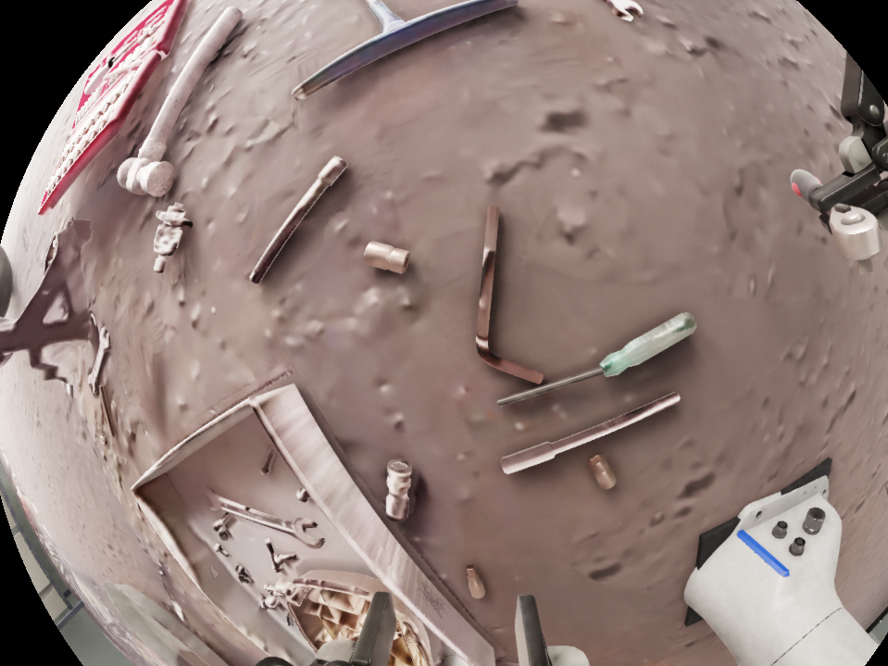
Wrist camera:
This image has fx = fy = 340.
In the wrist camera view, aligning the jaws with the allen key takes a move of 2 centimeters to the right and 15 centimeters up.
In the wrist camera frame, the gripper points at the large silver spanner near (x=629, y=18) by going up.
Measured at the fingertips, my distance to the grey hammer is 37 centimeters.
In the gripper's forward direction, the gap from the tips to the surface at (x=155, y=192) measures 8 centimeters.
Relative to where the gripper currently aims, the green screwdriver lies 15 centimeters to the right and 11 centimeters up.
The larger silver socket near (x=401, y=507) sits 12 centimeters from the gripper's fingertips.
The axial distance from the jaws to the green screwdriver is 9 centimeters.
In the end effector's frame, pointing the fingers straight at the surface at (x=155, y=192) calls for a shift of 26 centimeters to the left and 24 centimeters up.
